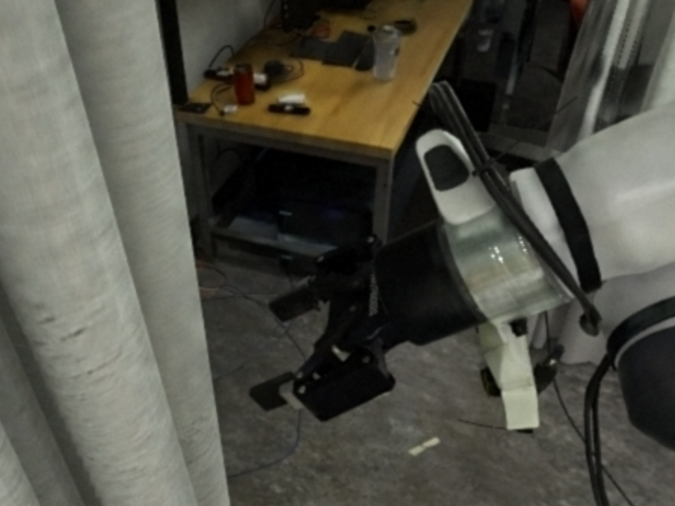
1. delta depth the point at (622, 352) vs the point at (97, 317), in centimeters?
11.6 cm
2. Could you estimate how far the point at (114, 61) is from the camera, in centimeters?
33.8 cm
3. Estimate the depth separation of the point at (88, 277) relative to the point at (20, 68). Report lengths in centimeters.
5.4 cm
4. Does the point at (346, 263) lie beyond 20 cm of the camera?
yes
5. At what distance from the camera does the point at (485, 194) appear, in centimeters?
40.3 cm
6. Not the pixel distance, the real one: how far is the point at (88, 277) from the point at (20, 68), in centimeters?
9.6 cm
